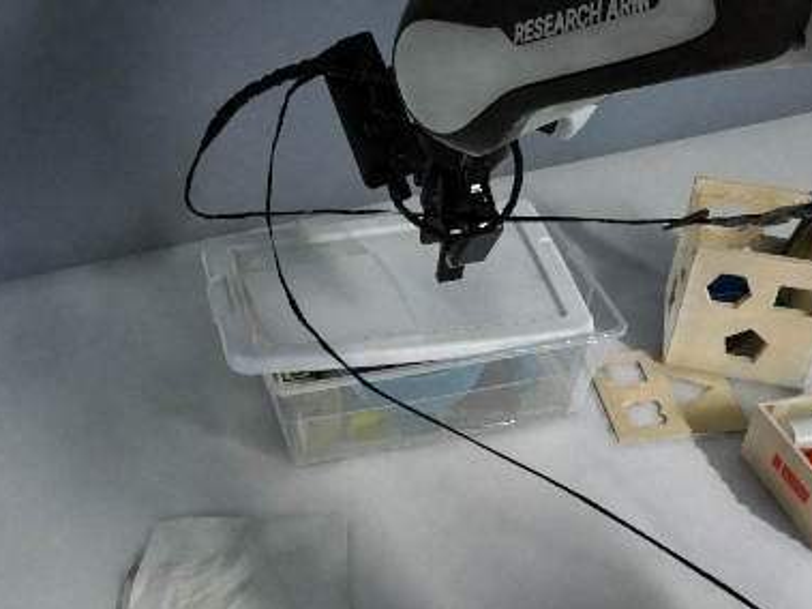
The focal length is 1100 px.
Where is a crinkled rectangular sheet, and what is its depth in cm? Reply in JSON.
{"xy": [221, 560], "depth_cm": 92.2}
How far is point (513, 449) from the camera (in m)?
1.03
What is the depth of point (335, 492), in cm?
99.0
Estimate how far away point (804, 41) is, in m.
0.47
